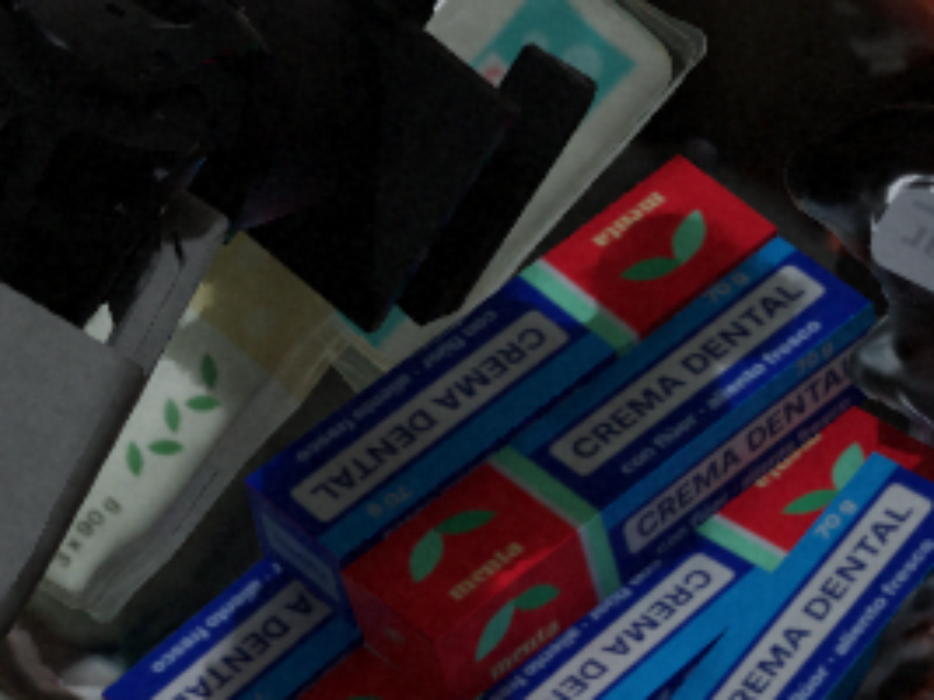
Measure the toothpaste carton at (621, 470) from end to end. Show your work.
Actual size ≈ 14.7 cm
Opposite edges: (381, 656), (856, 290)
Size in pixels = sqrt((856 - 381)^2 + (656 - 290)^2) = 600 px
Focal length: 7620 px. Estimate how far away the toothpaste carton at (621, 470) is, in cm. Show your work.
Distance from the camera = focal length * actual size / size in pixels = 7620 * 14.7 / 600 = 186.7 cm
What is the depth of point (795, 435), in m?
1.85
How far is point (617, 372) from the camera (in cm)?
185.2
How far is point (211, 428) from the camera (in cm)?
185.6
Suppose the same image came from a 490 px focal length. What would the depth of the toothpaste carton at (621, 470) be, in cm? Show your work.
Distance from the camera = focal length * actual size / size in pixels = 490 * 14.7 / 600 = 12.0 cm
